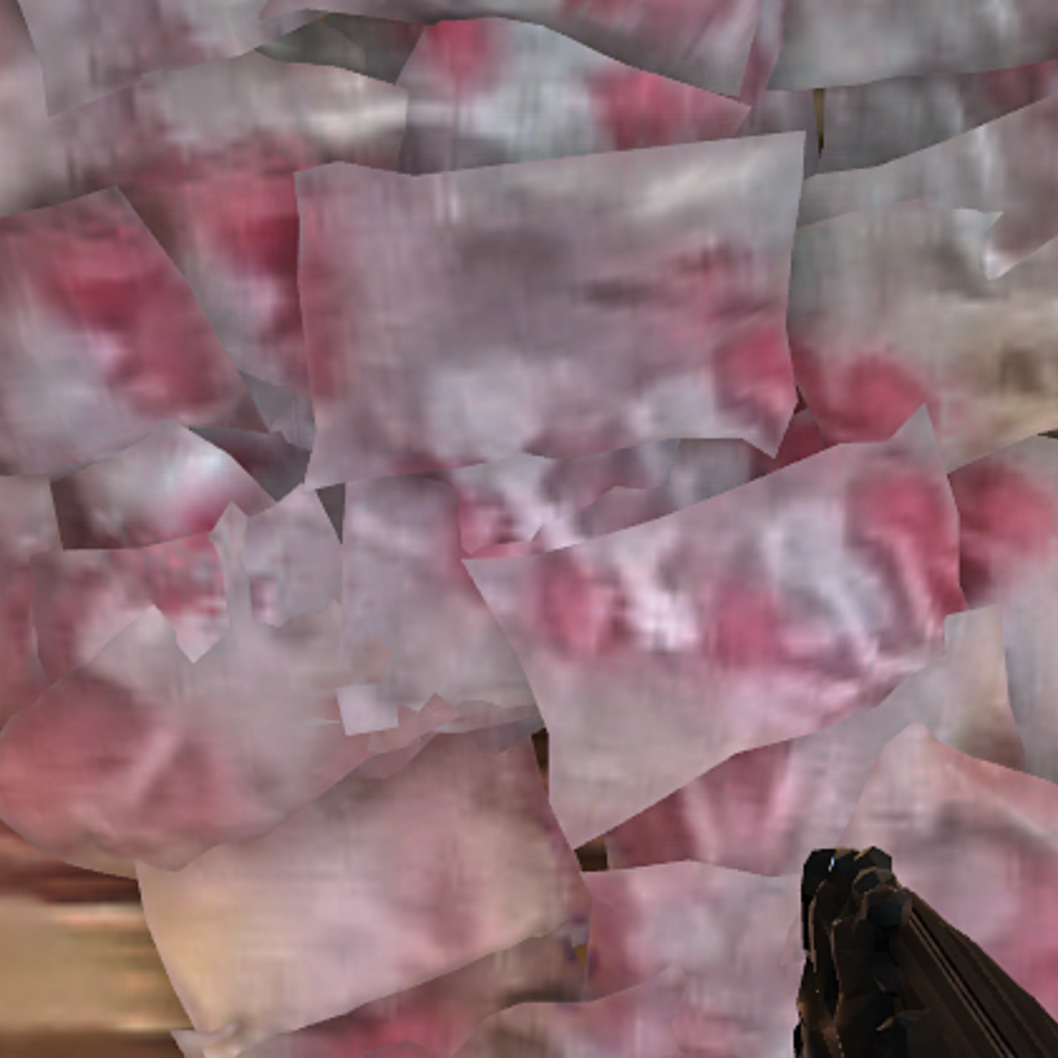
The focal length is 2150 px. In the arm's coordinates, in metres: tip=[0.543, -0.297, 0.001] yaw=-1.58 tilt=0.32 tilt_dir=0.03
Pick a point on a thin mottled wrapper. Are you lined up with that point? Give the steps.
Thin mottled wrapper: at (84, 608)
Where the gripper would land: (394, 490)
Error right in the image ≈ -0.029 m
Error up in the image ≈ -0.013 m
Image right, in the arm's axes = (cos(yaw), sin(yaw)) = (cos(-1.58), sin(-1.58)) = (-0.009, -1.000)
Image up, in the arm's axes = (-sin(yaw), cos(yaw)) = (1.000, -0.009)
Move = error right × image right + error up × image up = -0.029 × (-0.009, -1.000) + (-0.013) × (1.000, -0.009) = (-0.013, 0.029) m
Target = tip + move = (0.543, -0.297) + (-0.013, 0.029) = (0.530, -0.268) m
Distance to move = √((-0.013)² + 0.029²) = 0.032 m
Lined up (within 0.02 m)? 0.032 ≥ 0.02, so no
